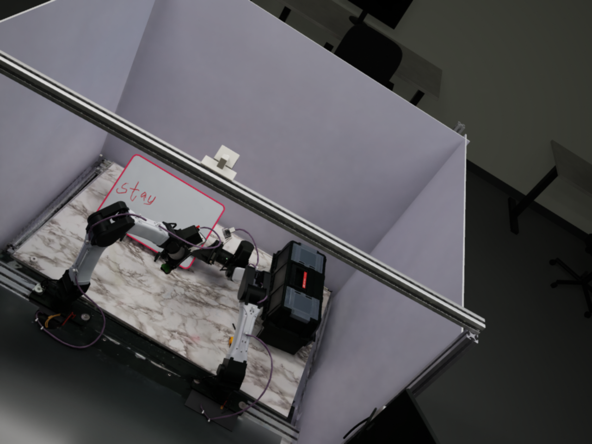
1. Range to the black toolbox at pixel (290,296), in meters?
2.32 m
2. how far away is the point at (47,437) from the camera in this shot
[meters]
1.75 m
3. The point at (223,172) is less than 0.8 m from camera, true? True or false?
false
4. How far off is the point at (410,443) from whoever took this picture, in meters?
1.38 m
